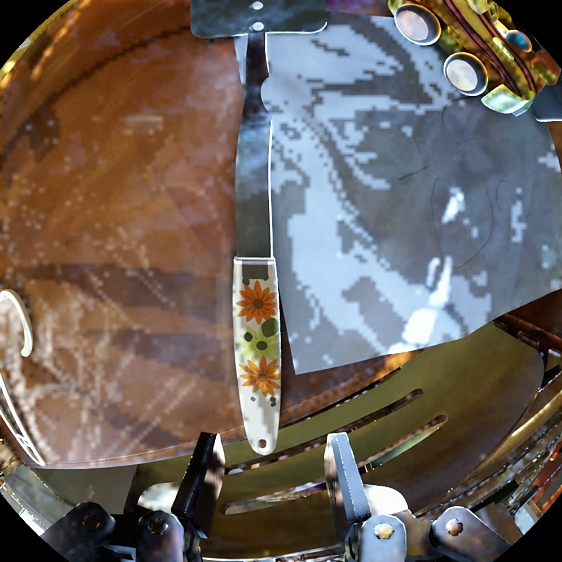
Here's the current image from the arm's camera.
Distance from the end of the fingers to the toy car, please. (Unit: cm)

21.7 cm

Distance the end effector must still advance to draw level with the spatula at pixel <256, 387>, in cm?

3.7 cm

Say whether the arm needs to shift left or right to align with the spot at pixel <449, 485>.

right

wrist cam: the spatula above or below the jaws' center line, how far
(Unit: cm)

up: 0.6 cm

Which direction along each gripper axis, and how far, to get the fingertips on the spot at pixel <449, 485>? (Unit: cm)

right: 12.4 cm, down: 8.5 cm and forward: 0.5 cm

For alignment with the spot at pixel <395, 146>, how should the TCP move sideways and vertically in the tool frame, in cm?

right: 6.0 cm and up: 12.7 cm

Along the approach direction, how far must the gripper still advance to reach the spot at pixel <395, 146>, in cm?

4.3 cm

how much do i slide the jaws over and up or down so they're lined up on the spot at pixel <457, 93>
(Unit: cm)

right: 11.3 cm and up: 17.7 cm

